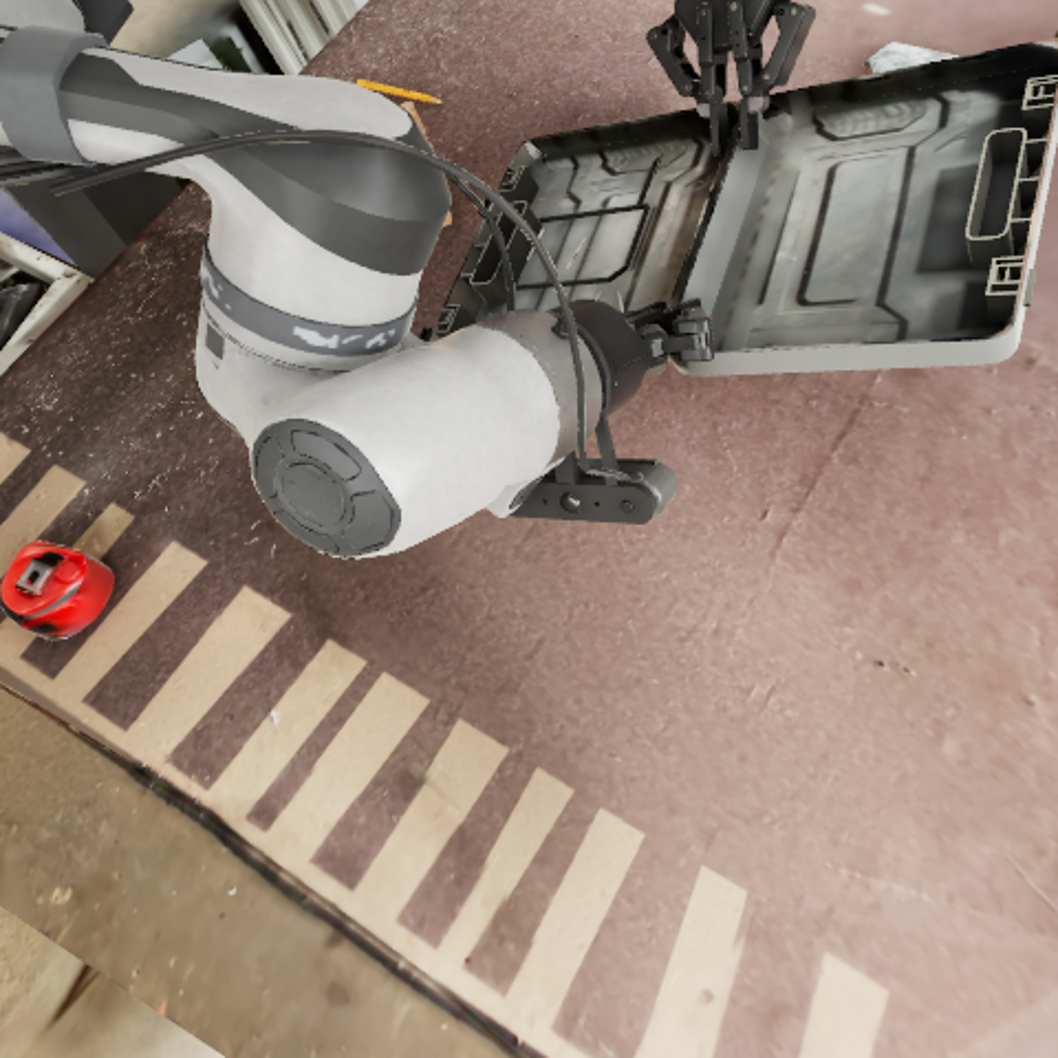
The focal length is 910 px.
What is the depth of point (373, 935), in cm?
68.9
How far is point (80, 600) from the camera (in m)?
0.754
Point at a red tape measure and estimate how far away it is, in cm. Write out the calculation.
Position in the image: (42, 574)
Endpoints: (33, 634), (75, 549)
Size in pixels = √((75 - 33)² + (634 - 549)²) = 95 px
True size ≈ 7.5 cm
Depth = focal length · true size / size in pixels = 910 · 7.5 / 95 = 71.8 cm
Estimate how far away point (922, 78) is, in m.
0.694
